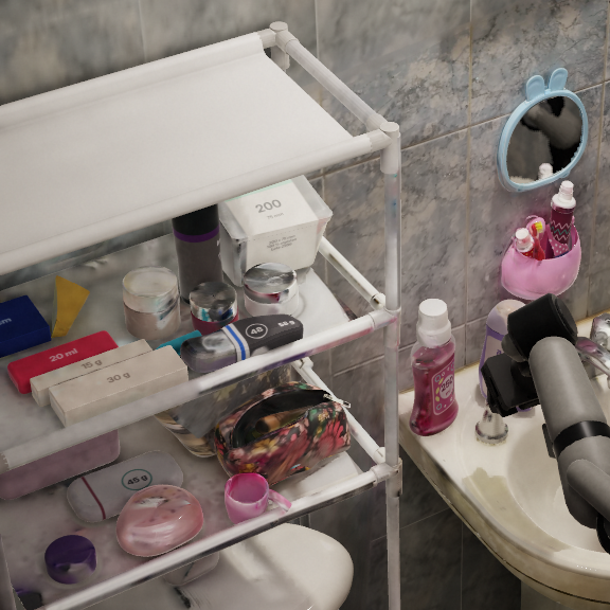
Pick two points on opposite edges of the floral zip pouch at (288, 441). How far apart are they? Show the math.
Physical size ~ 10.1 cm
Opposite edges: (266, 389), (301, 472)
Apparent size = sqrt((301 - 266)**2 + (472 - 389)**2) = 90 px
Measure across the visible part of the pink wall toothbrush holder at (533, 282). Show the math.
Physical size ~ 10.9 cm
Opposite edges: (502, 276), (581, 250)
Apparent size = sqrt((581 - 502)**2 + (276 - 250)**2) = 83 px
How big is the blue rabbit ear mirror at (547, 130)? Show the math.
Physical size ~ 14.3 cm
Opposite edges: (516, 191), (569, 90)
Apparent size = sqrt((569 - 516)**2 + (191 - 90)**2) = 114 px
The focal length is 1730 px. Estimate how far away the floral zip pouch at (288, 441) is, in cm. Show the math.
Depth = focal length * physical size / apparent size = 1730 * 10.1 / 90 = 194.1 cm
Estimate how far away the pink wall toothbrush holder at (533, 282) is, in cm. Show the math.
Depth = focal length * physical size / apparent size = 1730 * 10.9 / 83 = 227.2 cm
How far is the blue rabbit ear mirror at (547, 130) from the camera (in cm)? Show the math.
Depth = focal length * physical size / apparent size = 1730 * 14.3 / 114 = 217.0 cm
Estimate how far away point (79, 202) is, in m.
1.620
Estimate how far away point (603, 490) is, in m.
1.688
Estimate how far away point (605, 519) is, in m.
1.698
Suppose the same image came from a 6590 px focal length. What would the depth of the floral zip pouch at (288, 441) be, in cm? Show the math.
Depth = focal length * physical size / apparent size = 6590 * 10.1 / 90 = 739.5 cm
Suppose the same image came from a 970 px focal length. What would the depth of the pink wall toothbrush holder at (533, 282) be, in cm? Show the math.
Depth = focal length * physical size / apparent size = 970 * 10.9 / 83 = 127.4 cm
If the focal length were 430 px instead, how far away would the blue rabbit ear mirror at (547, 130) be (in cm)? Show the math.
Depth = focal length * physical size / apparent size = 430 * 14.3 / 114 = 53.9 cm
